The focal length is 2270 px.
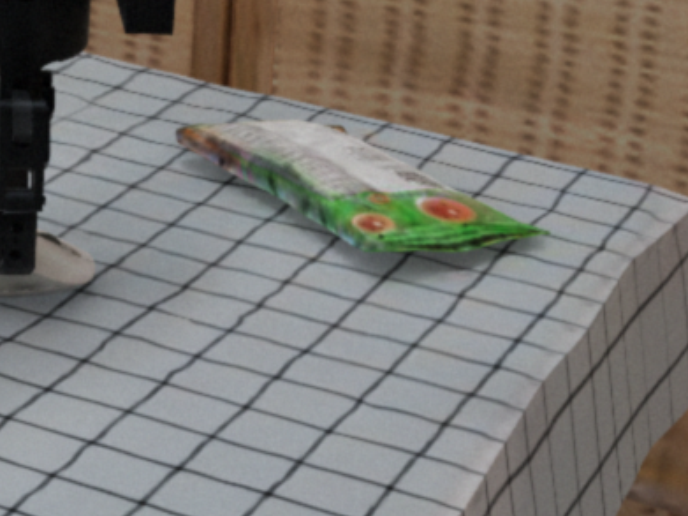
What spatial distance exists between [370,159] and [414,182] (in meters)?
0.04

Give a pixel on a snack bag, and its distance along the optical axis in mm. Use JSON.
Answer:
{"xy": [303, 168], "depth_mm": 1378}

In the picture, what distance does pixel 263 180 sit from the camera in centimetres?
140.3

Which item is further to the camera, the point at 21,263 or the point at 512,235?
the point at 512,235

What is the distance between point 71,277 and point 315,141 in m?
0.23

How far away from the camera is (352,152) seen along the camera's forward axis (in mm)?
1415

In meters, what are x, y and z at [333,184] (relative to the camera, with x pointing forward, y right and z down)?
(1.363, -0.006, -0.044)

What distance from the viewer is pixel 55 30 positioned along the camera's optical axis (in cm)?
118.3

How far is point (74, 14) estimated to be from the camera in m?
1.19

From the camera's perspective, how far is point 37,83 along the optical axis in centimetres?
119.0

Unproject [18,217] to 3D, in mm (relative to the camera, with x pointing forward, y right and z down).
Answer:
(1197, -172, -21)

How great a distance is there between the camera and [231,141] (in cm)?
142.7

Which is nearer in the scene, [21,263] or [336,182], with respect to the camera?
[21,263]

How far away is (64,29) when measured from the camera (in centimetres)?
118.6

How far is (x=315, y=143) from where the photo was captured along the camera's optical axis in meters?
1.42

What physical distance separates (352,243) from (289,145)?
0.364ft

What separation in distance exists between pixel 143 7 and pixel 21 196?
0.382 feet
